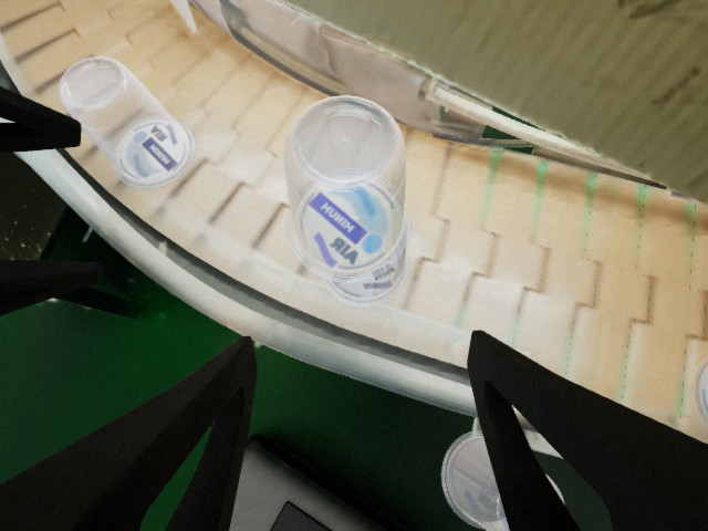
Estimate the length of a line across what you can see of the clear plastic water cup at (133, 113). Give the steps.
Actual size: about 5.2 cm
Endpoints: (99, 148), (152, 95)
Apparent size = sqrt((152 - 99)^2 + (148 - 95)^2) = 75 px
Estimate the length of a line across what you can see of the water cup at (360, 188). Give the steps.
Actual size: about 4.7 cm
Endpoints: (287, 192), (405, 187)
Apparent size = sqrt((405 - 287)^2 + (192 - 187)^2) = 118 px
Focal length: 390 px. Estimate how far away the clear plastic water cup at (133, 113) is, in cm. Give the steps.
Depth = focal length * actual size / apparent size = 390 * 5.2 / 75 = 27.0 cm
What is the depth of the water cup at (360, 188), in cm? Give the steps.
Depth = focal length * actual size / apparent size = 390 * 4.7 / 118 = 15.5 cm
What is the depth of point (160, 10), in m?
0.358
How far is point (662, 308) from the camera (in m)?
0.276
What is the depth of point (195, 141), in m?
0.318
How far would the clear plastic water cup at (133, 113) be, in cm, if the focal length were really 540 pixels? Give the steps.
Depth = focal length * actual size / apparent size = 540 * 5.2 / 75 = 37.4 cm
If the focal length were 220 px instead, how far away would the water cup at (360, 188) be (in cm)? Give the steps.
Depth = focal length * actual size / apparent size = 220 * 4.7 / 118 = 8.8 cm
